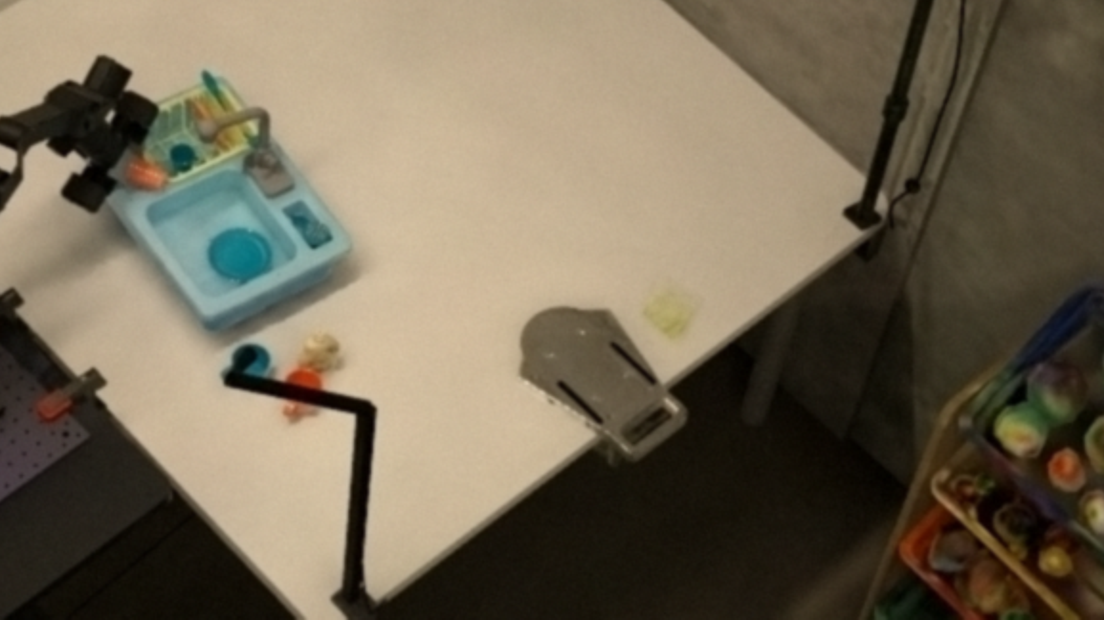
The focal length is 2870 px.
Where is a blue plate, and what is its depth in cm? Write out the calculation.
Location: (226, 255)
Edge pixels: (207, 254), (273, 254)
Span in the image = 273 − 207 = 66 px
True span ≈ 10.0 cm
Depth = focal length × true span / span in the image = 2870 × 10.0 / 66 = 434.8 cm
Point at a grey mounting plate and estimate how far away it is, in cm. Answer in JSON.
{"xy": [588, 391], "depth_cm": 430.3}
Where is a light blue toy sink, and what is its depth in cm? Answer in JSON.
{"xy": [232, 196], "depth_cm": 443.2}
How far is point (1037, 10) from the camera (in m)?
4.125
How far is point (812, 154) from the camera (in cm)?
464.6
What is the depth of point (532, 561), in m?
4.896
